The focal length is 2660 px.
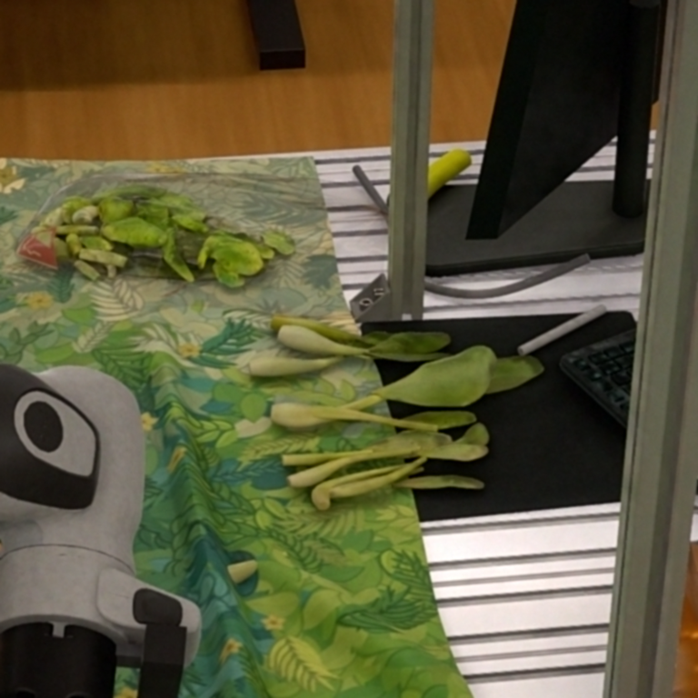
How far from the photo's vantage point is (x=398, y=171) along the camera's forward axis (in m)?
2.115

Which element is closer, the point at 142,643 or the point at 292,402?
the point at 142,643

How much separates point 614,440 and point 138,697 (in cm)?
55.3

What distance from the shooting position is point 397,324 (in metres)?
2.197

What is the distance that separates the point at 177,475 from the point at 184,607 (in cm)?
38.1

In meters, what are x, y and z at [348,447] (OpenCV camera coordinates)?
(0.000, 0.076, 2.065)

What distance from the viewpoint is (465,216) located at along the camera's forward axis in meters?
2.308

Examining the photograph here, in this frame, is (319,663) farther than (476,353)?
No

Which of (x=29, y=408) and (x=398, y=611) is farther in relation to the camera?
(x=398, y=611)

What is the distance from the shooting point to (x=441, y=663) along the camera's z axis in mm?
1848

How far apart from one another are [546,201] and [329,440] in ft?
1.235

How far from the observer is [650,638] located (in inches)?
53.36

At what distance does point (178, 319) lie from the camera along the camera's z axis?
2198mm

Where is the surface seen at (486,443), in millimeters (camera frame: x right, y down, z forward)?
(107, 74, 2070)

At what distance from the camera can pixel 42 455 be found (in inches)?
63.19

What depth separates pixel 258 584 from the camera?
192.9 cm

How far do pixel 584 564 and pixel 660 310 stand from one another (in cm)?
75.9
